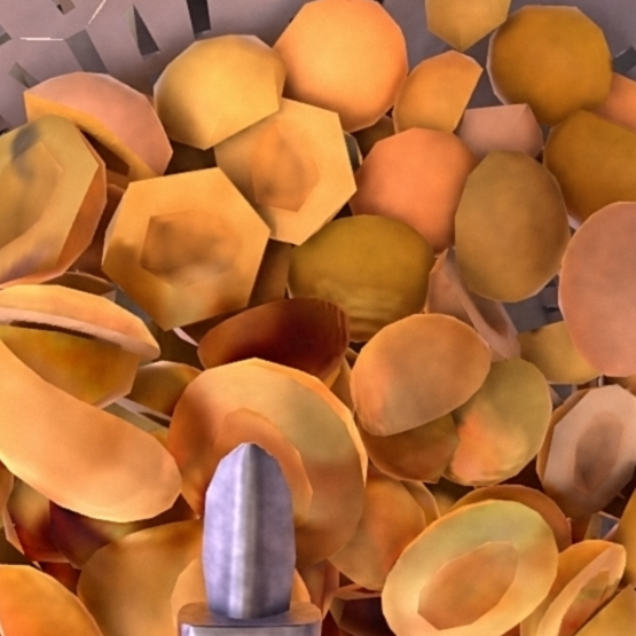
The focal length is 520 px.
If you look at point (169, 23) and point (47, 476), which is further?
point (169, 23)

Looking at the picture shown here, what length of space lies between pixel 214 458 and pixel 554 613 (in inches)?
4.15

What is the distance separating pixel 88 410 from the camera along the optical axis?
0.278 ft

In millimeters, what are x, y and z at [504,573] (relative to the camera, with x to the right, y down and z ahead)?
(50, 64, 116)

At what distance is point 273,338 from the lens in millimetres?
123

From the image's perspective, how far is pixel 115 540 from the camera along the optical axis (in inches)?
4.21

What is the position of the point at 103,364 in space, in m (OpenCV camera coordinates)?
(-0.048, 0.010, 0.109)

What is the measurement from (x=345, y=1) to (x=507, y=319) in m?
0.112

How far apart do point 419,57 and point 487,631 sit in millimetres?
254

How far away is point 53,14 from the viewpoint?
0.330 feet

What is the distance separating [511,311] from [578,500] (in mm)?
127

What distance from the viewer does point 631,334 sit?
0.322 ft

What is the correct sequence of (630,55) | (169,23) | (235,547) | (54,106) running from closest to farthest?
1. (235,547)
2. (54,106)
3. (169,23)
4. (630,55)

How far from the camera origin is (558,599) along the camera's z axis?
119 millimetres

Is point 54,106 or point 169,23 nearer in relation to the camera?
point 54,106

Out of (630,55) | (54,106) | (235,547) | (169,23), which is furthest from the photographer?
(630,55)

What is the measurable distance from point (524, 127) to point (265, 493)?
0.128 meters

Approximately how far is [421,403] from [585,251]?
0.173ft

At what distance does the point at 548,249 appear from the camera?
0.139 metres

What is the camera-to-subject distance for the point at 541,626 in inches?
4.68

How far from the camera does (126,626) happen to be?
99 millimetres

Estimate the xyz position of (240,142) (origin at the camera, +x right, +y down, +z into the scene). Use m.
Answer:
(-0.021, -0.050, 0.139)

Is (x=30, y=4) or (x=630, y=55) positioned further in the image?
(x=630, y=55)
